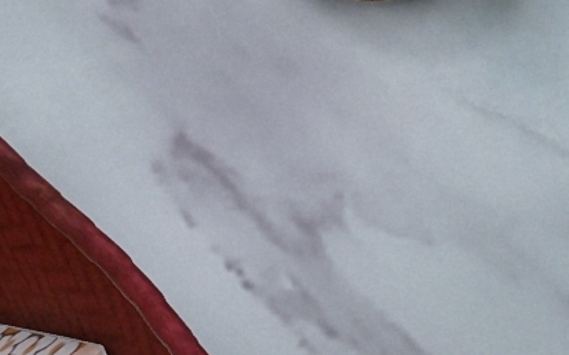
Pixel (228, 61): less than 200 centimeters from camera? (Y/N)
Y.
What's the as-the-crow-flies distance from pixel (365, 241) to pixel (199, 175) (cm)?
I get 7.5 centimeters.
At what distance from the camera does pixel (291, 21) appear (cm)?
65.1 centimeters.
Distance of pixel (199, 175) from the lens (cm)?
Pixel (199, 175) sits about 59.5 centimeters away.
how far apart pixel (491, 252) and pixel (553, 61)
Give it in cm.
Looks like 11.2 centimeters.
Pixel (228, 61) is how far from pixel (404, 191) (cm)?
Just about 10.3 centimeters.
